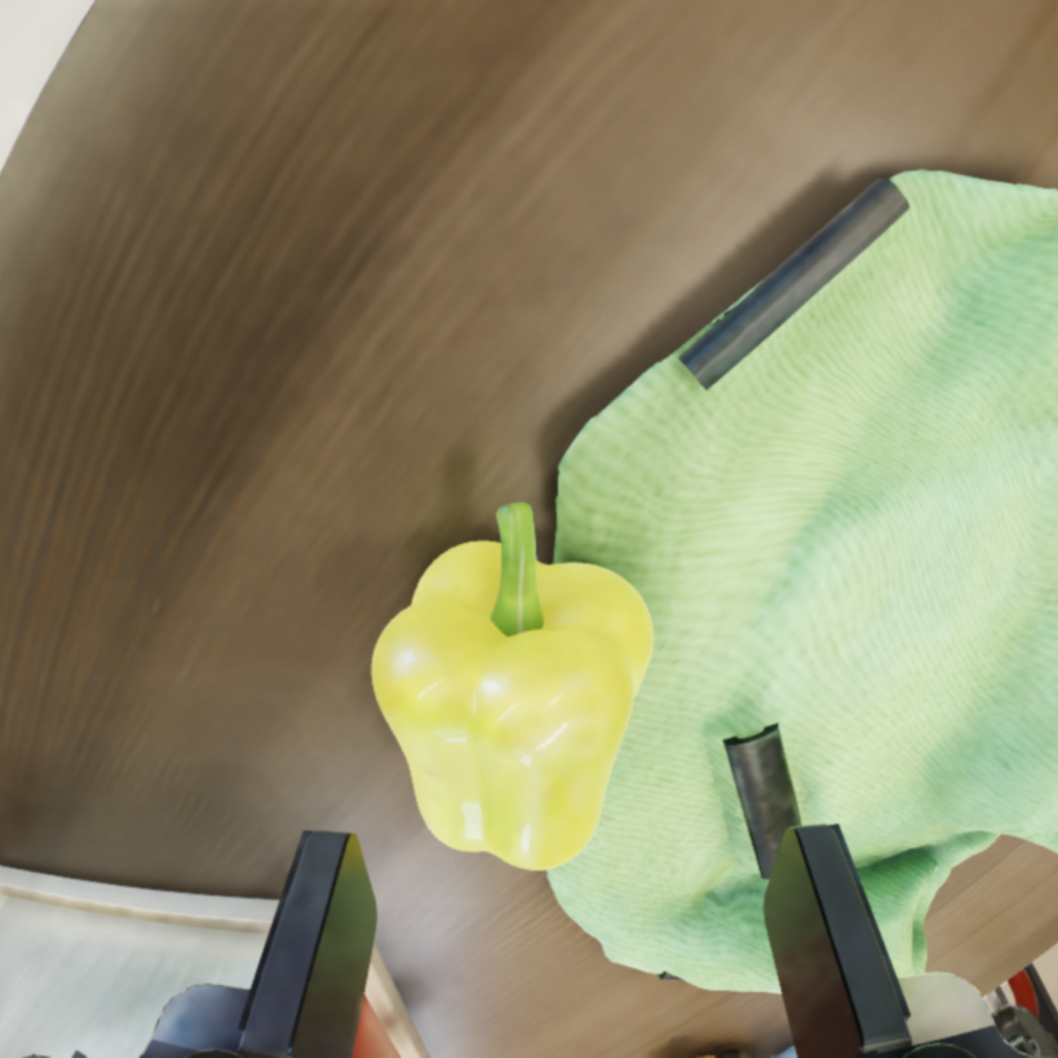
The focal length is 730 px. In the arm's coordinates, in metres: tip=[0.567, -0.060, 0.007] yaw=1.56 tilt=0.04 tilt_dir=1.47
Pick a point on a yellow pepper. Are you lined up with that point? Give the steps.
Yellow pepper: pixel (474, 667)
Where the gripper would land: (569, 799)
Gap right in the picture ≈ -0.013 m
Gap up in the picture ≈ 0.024 m
Picture right, in the arm's axes = (cos(yaw), sin(yaw)) = (cos(1.56), sin(1.56)) = (0.011, 1.000)
Picture up, in the arm's axes = (-sin(yaw), cos(yaw)) = (-1.000, 0.011)
Move = gap right × picture right + gap up × picture up = -0.013 × (0.011, 1.000) + 0.024 × (-1.000, 0.011) = (-0.024, -0.013) m
Target = tip + move = (0.567, -0.060) + (-0.024, -0.013) = (0.543, -0.073) m
Length of the move = √((-0.024)² + (-0.013)²) = 0.027 m
Lined up (within 0.02 m)? 0.027 ≥ 0.02, so no
